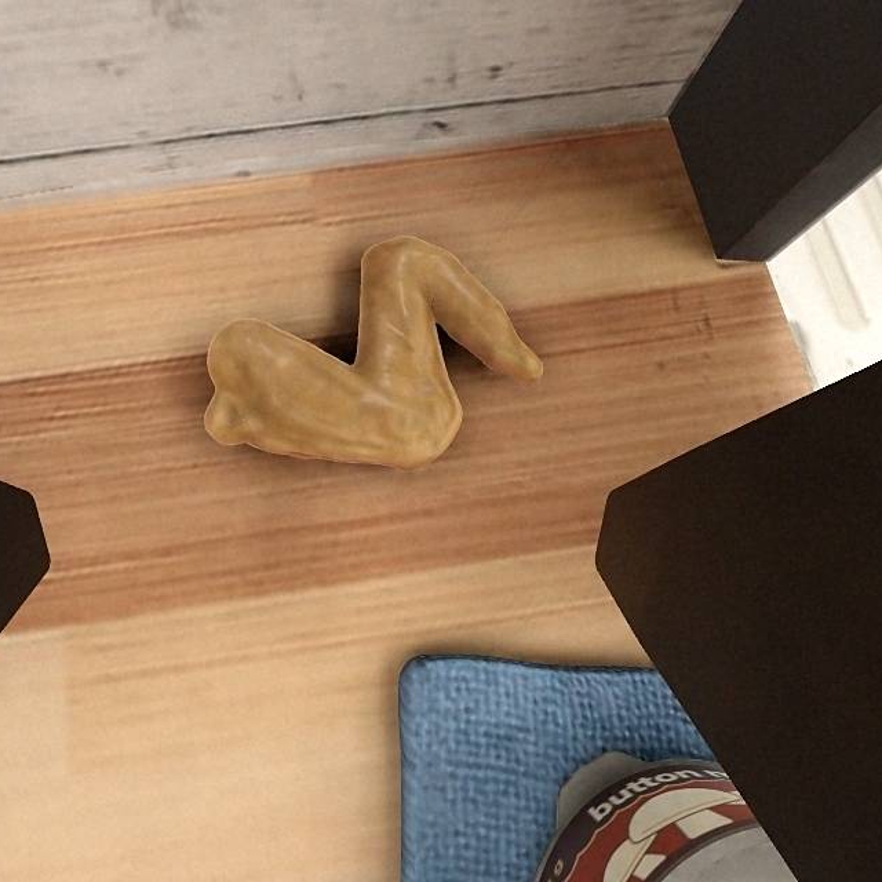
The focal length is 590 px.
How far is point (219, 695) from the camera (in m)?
0.127
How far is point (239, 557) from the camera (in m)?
0.135
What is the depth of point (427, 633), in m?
0.131
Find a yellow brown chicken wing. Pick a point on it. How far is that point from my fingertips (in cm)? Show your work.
Where the fingertips would meet: at (321, 526), depth ≈ 7.8 cm
Yellow brown chicken wing: at (394, 379), depth ≈ 12.6 cm
Ahead = object depth - fingertip depth = 12.6 - 7.8 = 4.8 cm
Right of the fingertips ≈ 1.3 cm
Down from the fingertips ≈ -2.4 cm
Total distance = √(ahead² + right² + down²) = √(4.8² + 1.3² + (-2.4)²) = 5.5 cm
